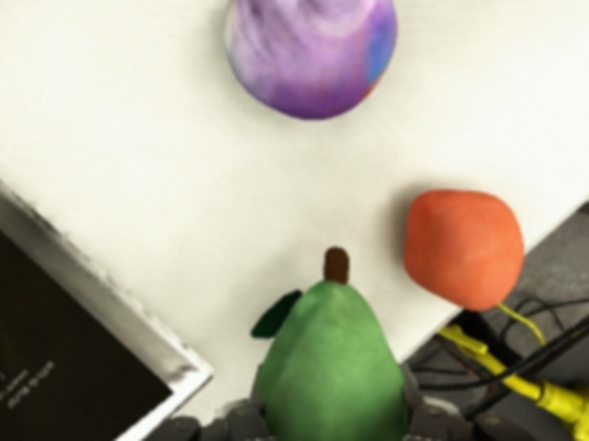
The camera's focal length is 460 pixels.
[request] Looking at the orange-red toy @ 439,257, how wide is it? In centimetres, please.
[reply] I'd put it at 4.8cm.
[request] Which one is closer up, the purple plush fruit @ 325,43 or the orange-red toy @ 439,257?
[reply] I'd say the purple plush fruit.
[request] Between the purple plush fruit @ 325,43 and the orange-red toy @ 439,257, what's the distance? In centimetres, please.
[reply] It's about 9.2cm.
